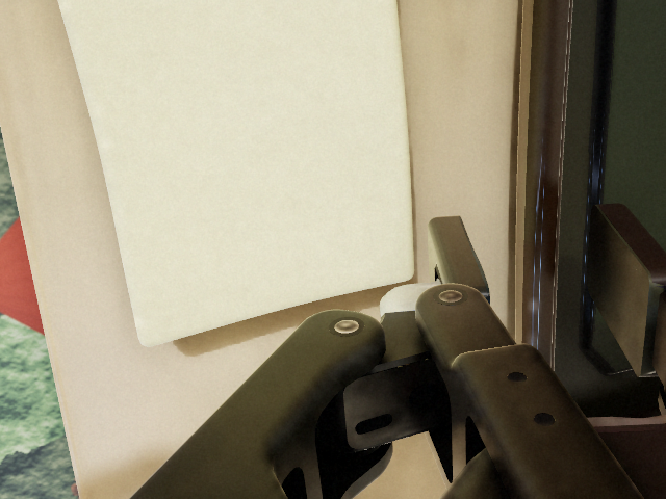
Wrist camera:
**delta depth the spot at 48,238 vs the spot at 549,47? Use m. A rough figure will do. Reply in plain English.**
Approximately 0.03m.

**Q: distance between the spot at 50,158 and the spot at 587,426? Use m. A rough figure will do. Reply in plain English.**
I get 0.13m.

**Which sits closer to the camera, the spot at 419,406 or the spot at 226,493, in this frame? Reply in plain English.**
The spot at 226,493 is nearer the lens.

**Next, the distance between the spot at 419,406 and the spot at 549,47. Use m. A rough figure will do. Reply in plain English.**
Estimated: 0.08m.

